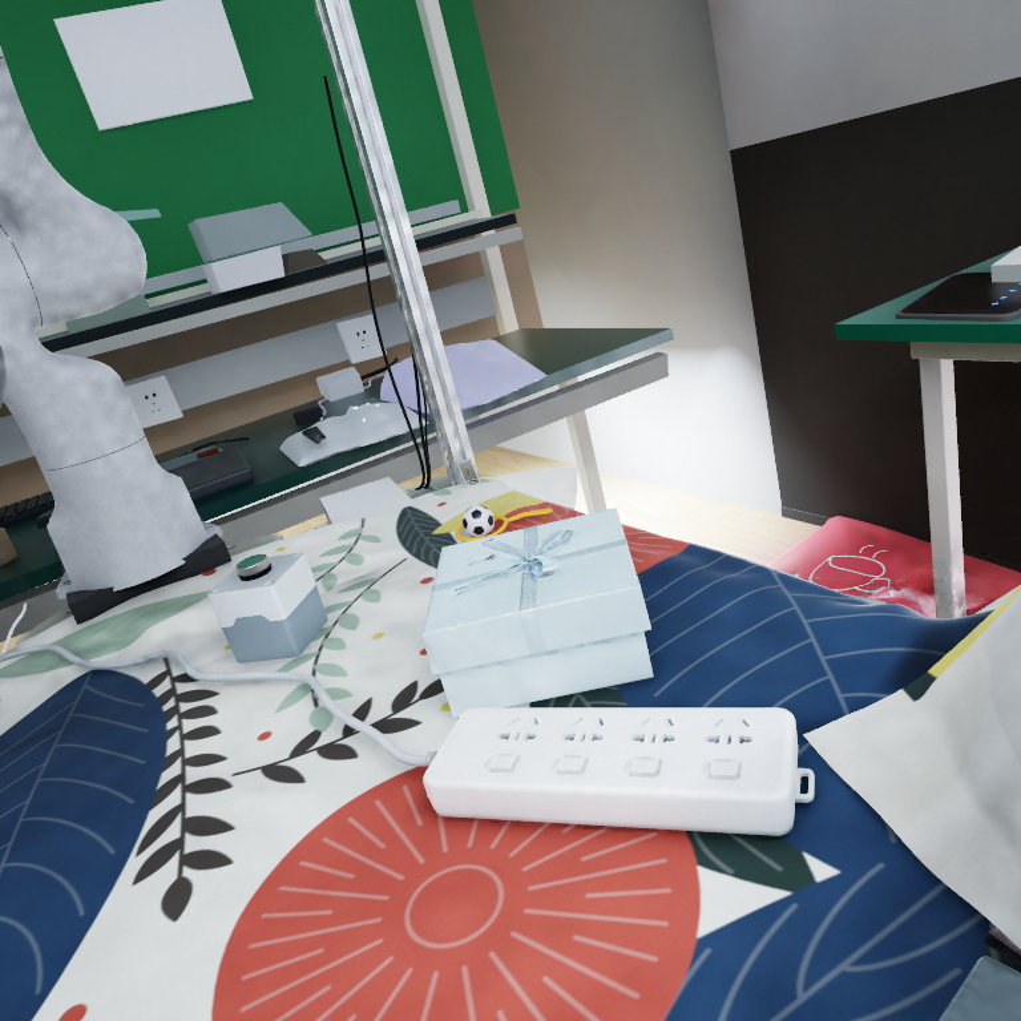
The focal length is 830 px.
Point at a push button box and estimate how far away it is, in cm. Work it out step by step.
Location: (262, 625)
Edge pixels: (250, 556), (287, 657)
Apparent size = sqrt((287 - 250)^2 + (657 - 556)^2) = 108 px
True size: about 9.6 cm
Depth = focal length * true size / apparent size = 830 * 9.6 / 108 = 73.8 cm
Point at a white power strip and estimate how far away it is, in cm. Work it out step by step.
Location: (590, 762)
Edge pixels: (425, 771), (813, 771)
Apparent size = 813 - 425 = 388 px
True size: about 21.7 cm
Depth = focal length * true size / apparent size = 830 * 21.7 / 388 = 46.4 cm
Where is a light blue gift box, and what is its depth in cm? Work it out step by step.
Location: (499, 676)
Edge pixels: (446, 695), (648, 654)
Apparent size = sqrt((648 - 446)^2 + (695 - 654)^2) = 206 px
True size: about 14.3 cm
Depth = focal length * true size / apparent size = 830 * 14.3 / 206 = 57.6 cm
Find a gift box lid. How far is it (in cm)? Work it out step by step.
Location: (540, 598)
Edge pixels: (426, 614), (633, 568)
Apparent size = sqrt((633 - 426)^2 + (614 - 568)^2) = 212 px
True size: about 14.8 cm
Depth = focal length * true size / apparent size = 830 * 14.8 / 212 = 57.9 cm
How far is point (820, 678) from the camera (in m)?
0.525
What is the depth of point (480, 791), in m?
0.469
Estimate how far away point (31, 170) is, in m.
0.784
